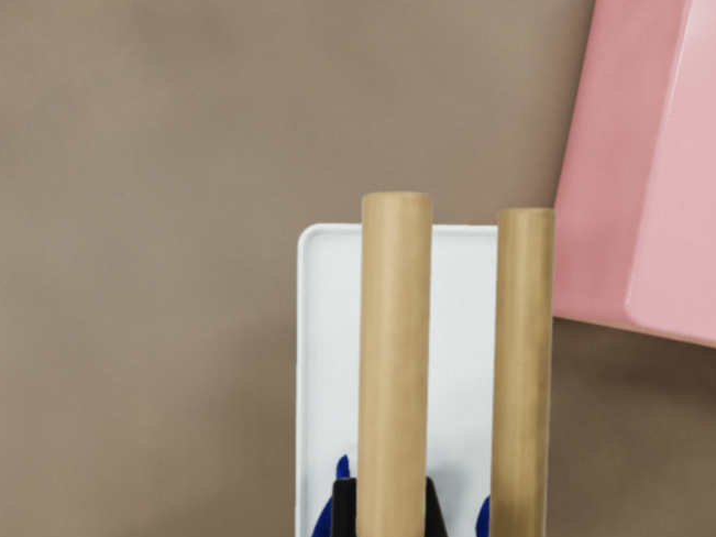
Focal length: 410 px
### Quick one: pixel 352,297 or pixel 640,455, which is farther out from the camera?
pixel 640,455

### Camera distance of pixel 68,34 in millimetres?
336

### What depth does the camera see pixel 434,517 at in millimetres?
94

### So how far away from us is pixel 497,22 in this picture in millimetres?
348

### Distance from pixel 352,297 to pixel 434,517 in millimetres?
127

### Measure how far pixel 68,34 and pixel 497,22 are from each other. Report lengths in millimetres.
365

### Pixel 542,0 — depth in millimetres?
349

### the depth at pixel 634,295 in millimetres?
255

